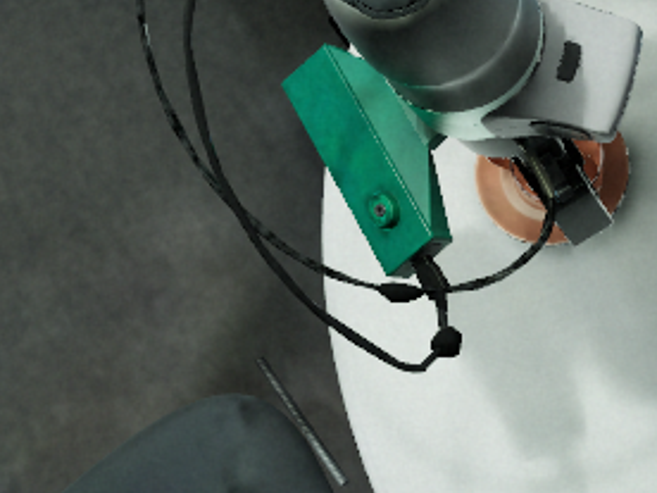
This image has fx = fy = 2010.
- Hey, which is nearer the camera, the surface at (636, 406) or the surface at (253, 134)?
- the surface at (636, 406)
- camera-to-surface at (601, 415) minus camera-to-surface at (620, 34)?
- 21 centimetres
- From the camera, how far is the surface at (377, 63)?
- 96 centimetres
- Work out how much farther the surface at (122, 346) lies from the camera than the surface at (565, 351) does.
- 126 centimetres
